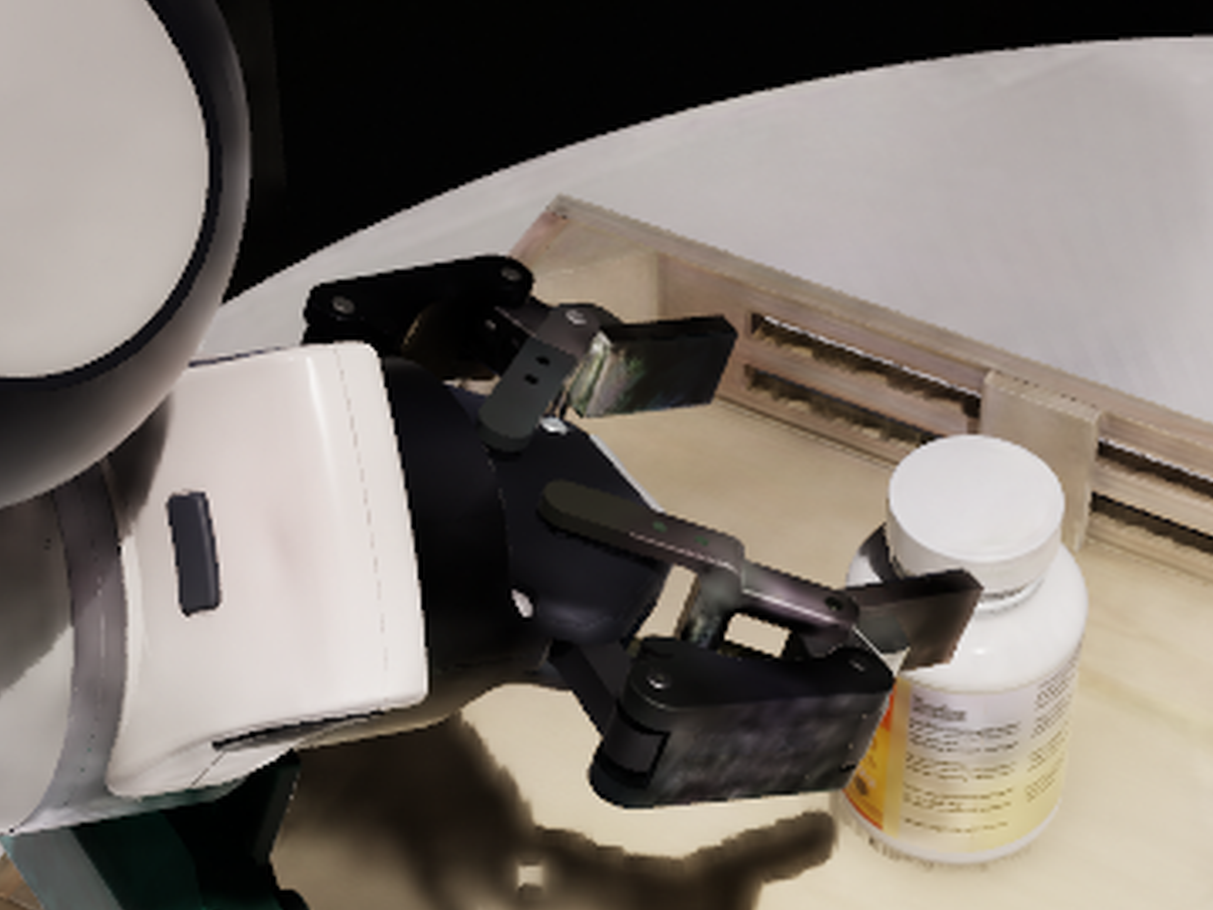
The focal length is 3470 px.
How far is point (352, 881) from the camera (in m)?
0.843
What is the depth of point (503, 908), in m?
0.835
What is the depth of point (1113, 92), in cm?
105.5
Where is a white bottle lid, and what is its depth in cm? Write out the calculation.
Pixel: (985, 487)
Edges: (889, 495), (1060, 529)
Apparent span = sqrt((1060 - 889)^2 + (529 - 495)^2) = 174 px
Real span: about 3.9 cm
Distance = focal length * real span / apparent span = 3470 * 3.9 / 174 = 77.8 cm
